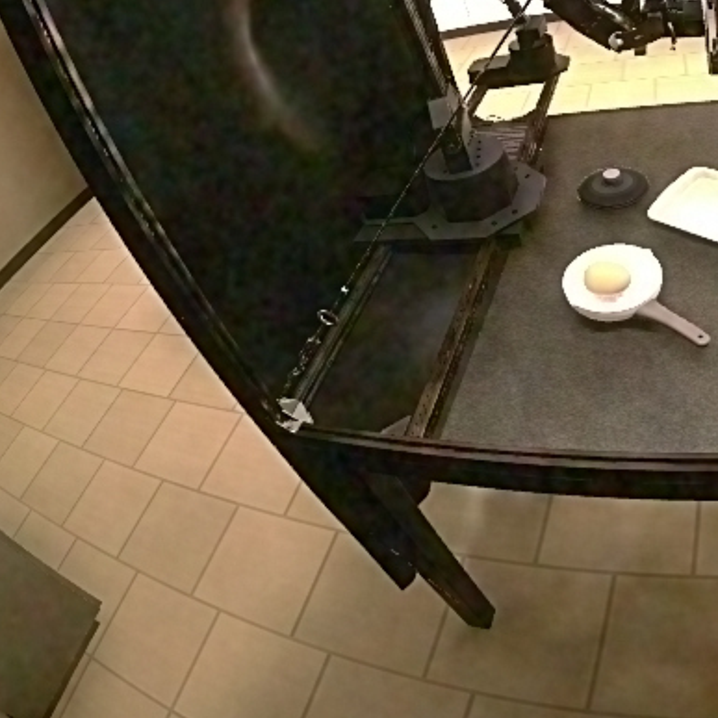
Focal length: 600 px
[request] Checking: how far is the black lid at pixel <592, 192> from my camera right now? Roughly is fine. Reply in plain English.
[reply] 79 centimeters, roughly.
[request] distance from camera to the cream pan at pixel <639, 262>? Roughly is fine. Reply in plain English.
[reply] Approximately 66 centimeters.
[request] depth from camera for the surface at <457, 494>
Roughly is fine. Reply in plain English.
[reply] It's roughly 145 centimeters from the lens.
